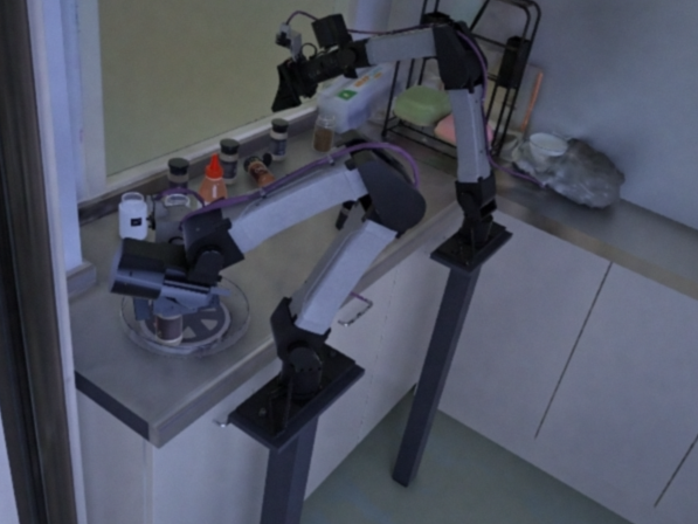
Weighing the surface at (406,330) against the surface at (101,326) for camera distance, the nearer is the surface at (101,326).
Weighing the surface at (389,455) against the surface at (424,181) for camera distance, the nearer is the surface at (424,181).
Measured from the camera, the green plastic dish @ (424,109) is one hundred eighty-seven centimetres away.
The 3D distance between the surface at (406,330) and the green plastic dish @ (424,109) comes to fifty-nine centimetres.
The estimated distance from the surface at (101,326) to the surface at (572,199) is one hundred twenty-one centimetres.
